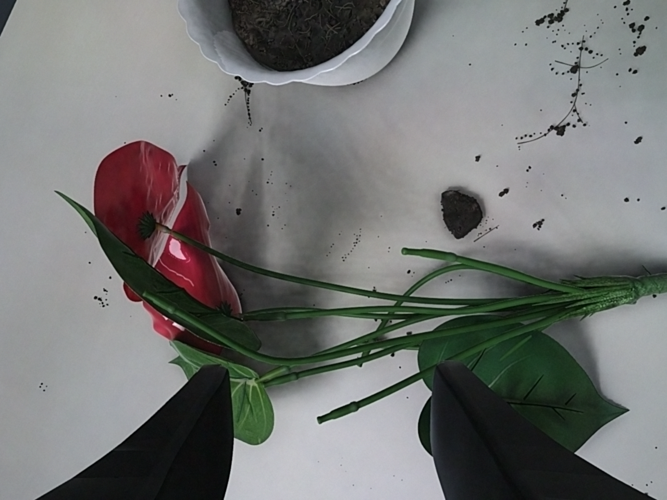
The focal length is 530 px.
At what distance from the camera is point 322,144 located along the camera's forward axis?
0.324 meters

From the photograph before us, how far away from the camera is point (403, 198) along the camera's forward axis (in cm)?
30.7

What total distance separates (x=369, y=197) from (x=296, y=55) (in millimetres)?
90

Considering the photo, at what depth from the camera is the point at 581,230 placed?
0.898 ft

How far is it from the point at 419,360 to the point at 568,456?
0.568 ft

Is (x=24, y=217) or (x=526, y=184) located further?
(x=24, y=217)

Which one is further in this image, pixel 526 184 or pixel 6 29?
pixel 6 29

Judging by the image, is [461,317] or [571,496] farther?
[461,317]

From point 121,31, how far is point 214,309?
246mm

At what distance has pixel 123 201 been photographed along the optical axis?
280 millimetres

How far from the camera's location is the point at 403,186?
30.7 centimetres

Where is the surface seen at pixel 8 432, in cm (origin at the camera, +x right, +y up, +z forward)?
(-25.7, -14.4, 41.9)

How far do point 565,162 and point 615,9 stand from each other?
0.261ft

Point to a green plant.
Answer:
(198, 305)

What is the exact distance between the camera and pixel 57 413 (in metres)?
0.401

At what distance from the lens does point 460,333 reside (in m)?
0.250

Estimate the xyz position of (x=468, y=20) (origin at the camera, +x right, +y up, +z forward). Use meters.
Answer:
(0.075, 0.127, 0.294)

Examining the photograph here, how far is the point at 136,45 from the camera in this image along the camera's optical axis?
374mm
